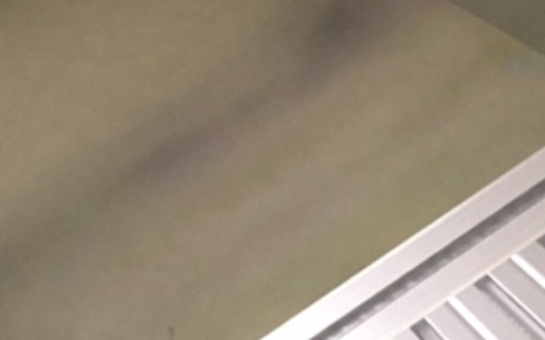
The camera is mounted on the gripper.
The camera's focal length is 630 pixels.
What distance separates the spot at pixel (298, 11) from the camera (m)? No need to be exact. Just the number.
1.7
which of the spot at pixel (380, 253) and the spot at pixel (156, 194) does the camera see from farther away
spot at pixel (156, 194)
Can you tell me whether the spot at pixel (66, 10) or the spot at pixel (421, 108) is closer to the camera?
spot at pixel (421, 108)
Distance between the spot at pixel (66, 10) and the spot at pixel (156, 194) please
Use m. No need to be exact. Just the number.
0.8
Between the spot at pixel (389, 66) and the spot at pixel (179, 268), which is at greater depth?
spot at pixel (389, 66)
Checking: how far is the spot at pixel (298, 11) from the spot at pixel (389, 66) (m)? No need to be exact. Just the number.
0.3
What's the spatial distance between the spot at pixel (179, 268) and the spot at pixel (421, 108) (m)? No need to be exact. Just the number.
0.6
